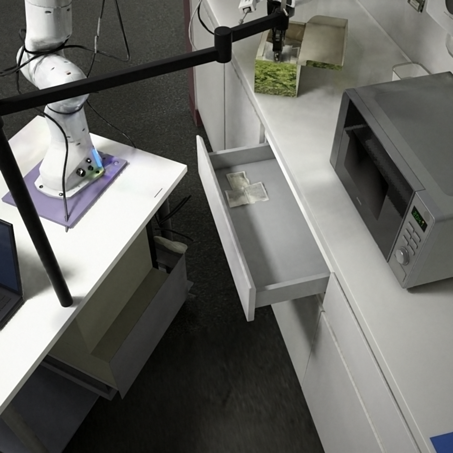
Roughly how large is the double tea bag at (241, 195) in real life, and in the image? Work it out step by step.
Physical size ≈ 12.5 cm
Endpoints: (227, 199), (265, 190)
Size in the image = √((265 - 227)² + (199 - 190)²) = 39 px
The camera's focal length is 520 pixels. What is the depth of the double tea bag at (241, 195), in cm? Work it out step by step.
Depth = focal length · physical size / size in the image = 520 · 12.5 / 39 = 166.7 cm
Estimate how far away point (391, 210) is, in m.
1.157
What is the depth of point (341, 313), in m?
1.294
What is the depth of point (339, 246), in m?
1.282
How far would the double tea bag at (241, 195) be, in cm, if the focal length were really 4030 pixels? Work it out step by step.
Depth = focal length · physical size / size in the image = 4030 · 12.5 / 39 = 1291.7 cm
